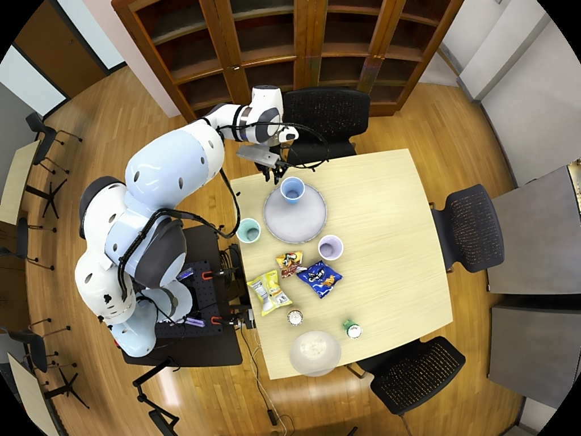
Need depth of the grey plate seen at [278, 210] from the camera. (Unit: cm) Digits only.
95.7
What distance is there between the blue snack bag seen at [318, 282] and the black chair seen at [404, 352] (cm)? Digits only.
77.2
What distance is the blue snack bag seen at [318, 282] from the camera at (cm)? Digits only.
85.2
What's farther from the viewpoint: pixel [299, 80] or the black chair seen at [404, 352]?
pixel [299, 80]
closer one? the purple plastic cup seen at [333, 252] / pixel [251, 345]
purple plastic cup seen at [333, 252]
